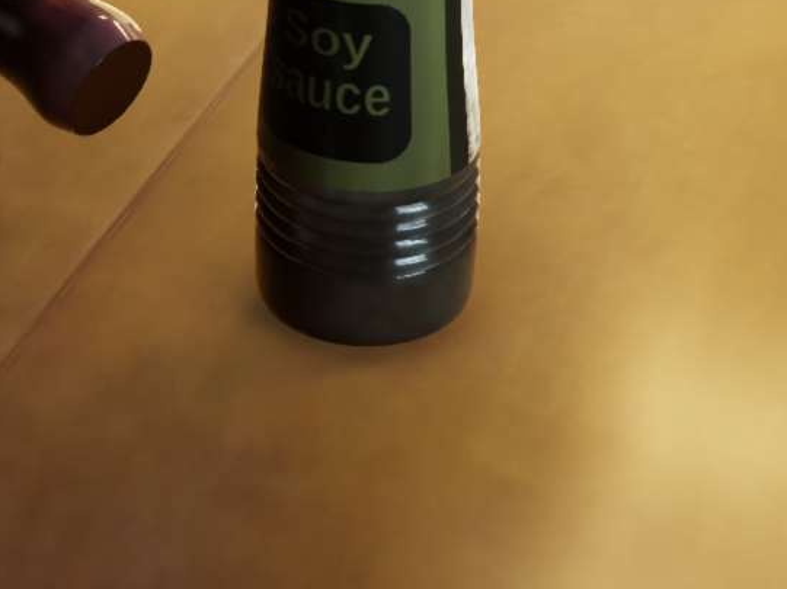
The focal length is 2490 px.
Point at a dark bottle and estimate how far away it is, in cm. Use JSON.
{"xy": [346, 163], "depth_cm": 72.2}
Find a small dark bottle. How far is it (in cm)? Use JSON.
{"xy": [42, 28], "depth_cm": 79.7}
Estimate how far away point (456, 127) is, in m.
0.73
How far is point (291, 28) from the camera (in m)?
0.71
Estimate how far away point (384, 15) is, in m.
0.70
